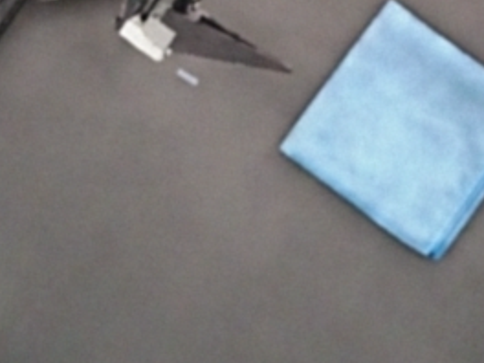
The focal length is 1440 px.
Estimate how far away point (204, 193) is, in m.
1.21
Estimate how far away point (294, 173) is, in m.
1.20
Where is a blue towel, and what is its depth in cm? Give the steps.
Pixel: (433, 107)
Opposite edges: (357, 205), (467, 56)
Span in the image = sqrt((467 - 357)^2 + (205 - 56)^2) = 185 px
Physical span ≈ 15.2 cm
Distance = focal length * physical span / span in the image = 1440 * 15.2 / 185 = 118.3 cm
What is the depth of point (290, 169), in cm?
120.2
